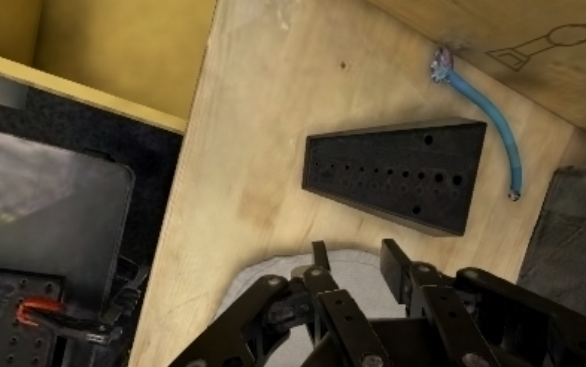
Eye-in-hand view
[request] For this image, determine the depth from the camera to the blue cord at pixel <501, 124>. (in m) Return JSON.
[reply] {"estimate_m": 0.358}
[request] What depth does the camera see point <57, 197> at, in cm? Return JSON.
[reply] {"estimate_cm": 36.6}
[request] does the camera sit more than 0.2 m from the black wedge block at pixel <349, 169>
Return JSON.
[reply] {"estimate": true}
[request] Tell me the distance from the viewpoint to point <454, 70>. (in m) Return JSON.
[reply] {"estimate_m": 0.348}
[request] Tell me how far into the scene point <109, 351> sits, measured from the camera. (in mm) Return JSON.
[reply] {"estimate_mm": 1067}
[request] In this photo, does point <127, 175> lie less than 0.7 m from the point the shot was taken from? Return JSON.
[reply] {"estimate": true}
